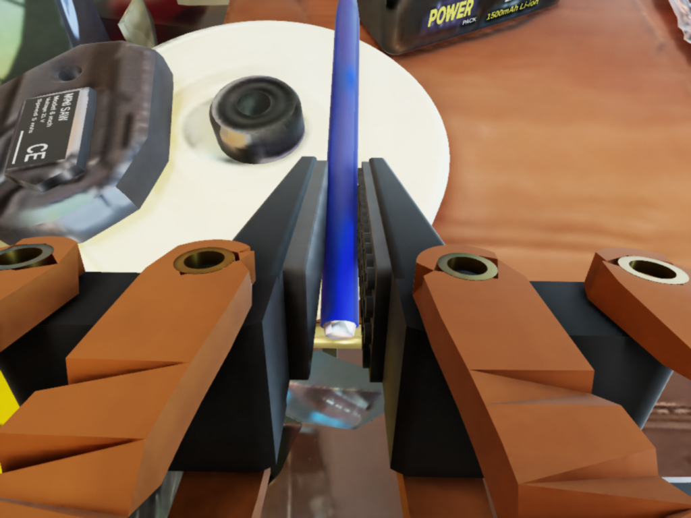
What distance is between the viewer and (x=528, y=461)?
0.065 ft

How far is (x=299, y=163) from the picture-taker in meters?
0.097

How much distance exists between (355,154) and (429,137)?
2.00 inches

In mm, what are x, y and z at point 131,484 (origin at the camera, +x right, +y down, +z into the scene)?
(-11, 12, 20)

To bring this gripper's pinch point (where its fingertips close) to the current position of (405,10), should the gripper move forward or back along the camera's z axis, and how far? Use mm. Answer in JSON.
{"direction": "forward", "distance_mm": 64}

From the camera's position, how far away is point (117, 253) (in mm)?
126

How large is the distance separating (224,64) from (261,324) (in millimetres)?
165

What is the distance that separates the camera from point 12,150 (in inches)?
4.61

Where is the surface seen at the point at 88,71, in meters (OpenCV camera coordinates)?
(-0.092, -0.067, 0.137)

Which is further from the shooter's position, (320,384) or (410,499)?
(320,384)

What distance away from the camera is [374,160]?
0.101 meters

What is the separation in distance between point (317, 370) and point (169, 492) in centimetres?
22.2

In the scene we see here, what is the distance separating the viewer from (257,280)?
0.147ft

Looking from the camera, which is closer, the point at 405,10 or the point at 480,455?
the point at 480,455

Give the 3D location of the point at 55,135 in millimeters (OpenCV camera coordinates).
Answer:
(-90, -38, 119)

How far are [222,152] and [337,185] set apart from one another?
0.059m

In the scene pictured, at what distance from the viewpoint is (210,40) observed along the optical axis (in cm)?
17.5

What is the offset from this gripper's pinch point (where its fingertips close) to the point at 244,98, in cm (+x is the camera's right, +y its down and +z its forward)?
(-3.5, -4.0, 2.9)

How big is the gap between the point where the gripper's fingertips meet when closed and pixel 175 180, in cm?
6.6

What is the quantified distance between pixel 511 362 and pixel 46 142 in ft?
0.474

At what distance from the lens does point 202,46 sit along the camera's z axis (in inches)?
6.80

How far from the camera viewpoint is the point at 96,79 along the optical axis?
135mm

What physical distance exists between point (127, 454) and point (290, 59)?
7.07 inches

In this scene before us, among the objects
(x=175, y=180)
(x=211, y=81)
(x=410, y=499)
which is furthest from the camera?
(x=211, y=81)

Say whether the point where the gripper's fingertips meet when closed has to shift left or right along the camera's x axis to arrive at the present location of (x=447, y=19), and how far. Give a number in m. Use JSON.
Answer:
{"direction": "right", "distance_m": 0.050}

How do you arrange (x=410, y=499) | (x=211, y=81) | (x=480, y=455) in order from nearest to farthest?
(x=480, y=455) < (x=410, y=499) < (x=211, y=81)
